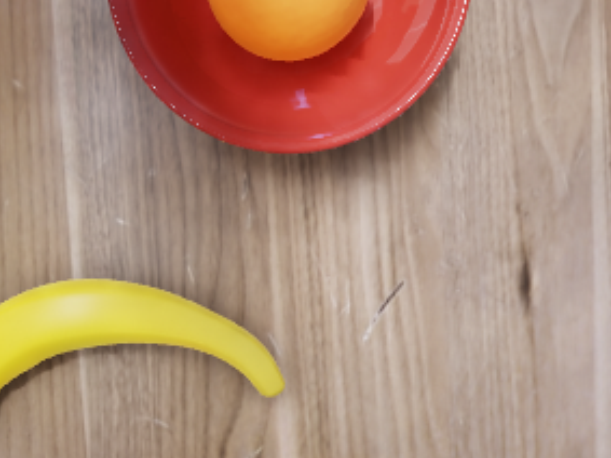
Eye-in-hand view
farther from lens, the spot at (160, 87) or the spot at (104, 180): the spot at (104, 180)
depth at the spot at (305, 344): 15.0 inches
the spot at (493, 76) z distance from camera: 15.3 inches
